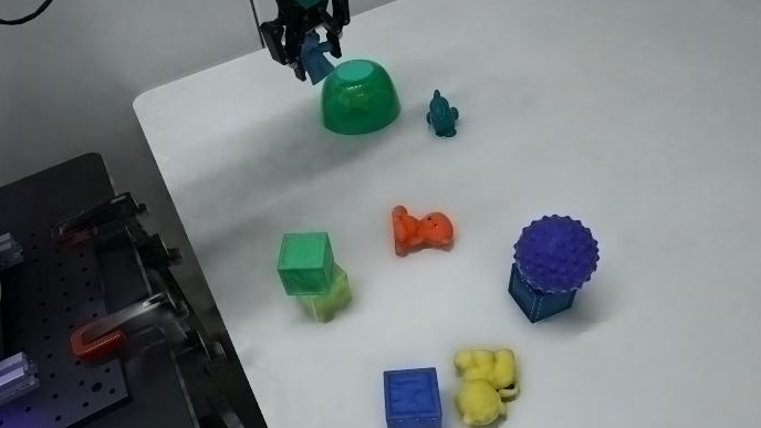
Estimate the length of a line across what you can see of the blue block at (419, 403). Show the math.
Real span: about 5.4 cm
Endpoints: (385, 406), (440, 402)
Span in pixels = sqrt((440 - 385)^2 + (406 - 402)^2) = 55 px
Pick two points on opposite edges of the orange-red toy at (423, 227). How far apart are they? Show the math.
Real span: about 8.1 cm
Endpoints: (393, 231), (452, 225)
Span in pixels = sqrt((452 - 393)^2 + (231 - 225)^2) = 59 px
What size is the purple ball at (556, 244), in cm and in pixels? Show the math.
Real span: about 8.4 cm
Endpoints: (556, 214), (556, 294)
Span in pixels = 294 - 214 = 80 px
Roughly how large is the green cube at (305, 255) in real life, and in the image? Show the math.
Real span: about 7.3 cm
Endpoints: (305, 233), (305, 295)
Span in pixels = 295 - 233 = 62 px
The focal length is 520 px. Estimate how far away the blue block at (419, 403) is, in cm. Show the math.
Depth = focal length * real span / span in pixels = 520 * 5.4 / 55 = 51.1 cm
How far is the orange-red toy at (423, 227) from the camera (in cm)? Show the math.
Depth = focal length * real span / span in pixels = 520 * 8.1 / 59 = 71.4 cm
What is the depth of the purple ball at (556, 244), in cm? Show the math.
Depth = focal length * real span / span in pixels = 520 * 8.4 / 80 = 54.6 cm
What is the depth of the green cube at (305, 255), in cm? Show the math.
Depth = focal length * real span / span in pixels = 520 * 7.3 / 62 = 61.2 cm
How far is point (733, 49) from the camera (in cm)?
93.5
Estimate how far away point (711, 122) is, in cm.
81.3
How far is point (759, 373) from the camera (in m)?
0.543
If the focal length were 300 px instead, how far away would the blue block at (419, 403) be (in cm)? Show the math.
Depth = focal length * real span / span in pixels = 300 * 5.4 / 55 = 29.5 cm
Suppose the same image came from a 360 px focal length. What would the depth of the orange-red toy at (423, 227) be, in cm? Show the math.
Depth = focal length * real span / span in pixels = 360 * 8.1 / 59 = 49.4 cm
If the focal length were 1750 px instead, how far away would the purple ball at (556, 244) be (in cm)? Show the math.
Depth = focal length * real span / span in pixels = 1750 * 8.4 / 80 = 183.8 cm
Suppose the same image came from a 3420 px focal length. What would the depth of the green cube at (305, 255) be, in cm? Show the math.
Depth = focal length * real span / span in pixels = 3420 * 7.3 / 62 = 402.7 cm
